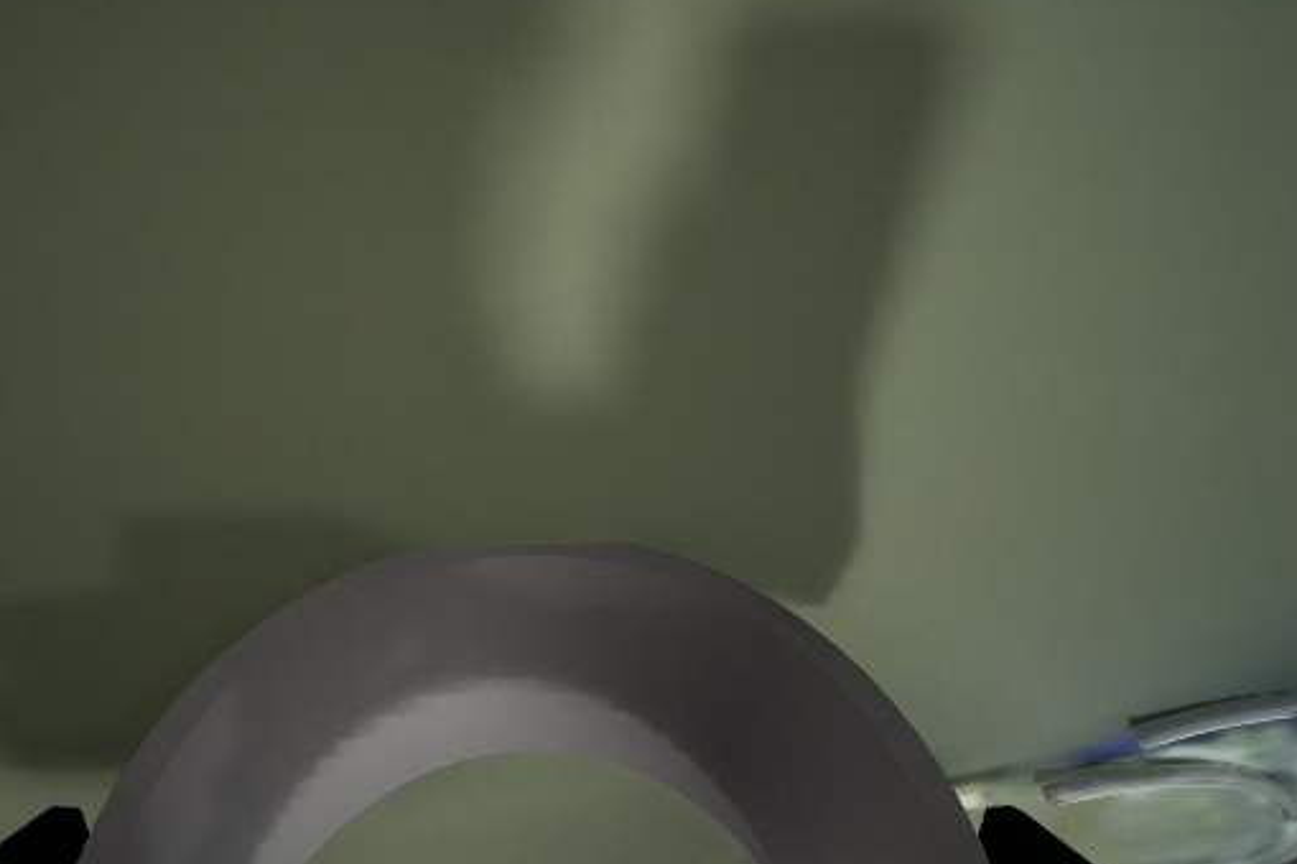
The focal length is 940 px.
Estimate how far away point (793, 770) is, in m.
0.115
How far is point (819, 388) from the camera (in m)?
0.100
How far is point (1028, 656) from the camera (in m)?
0.137
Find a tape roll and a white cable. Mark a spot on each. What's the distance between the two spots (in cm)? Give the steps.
Tape roll: at (686, 663), depth ≈ 12.0 cm
White cable: at (1247, 778), depth ≈ 16.3 cm
Gap across the image ≈ 10.7 cm
Depth gap = 16.3 - 12.0 = 4.3 cm
Total distance = sqrt(gap across the image^2 + depth gap^2) = sqrt(10.7^2 + 4.3^2) = 11.5 cm
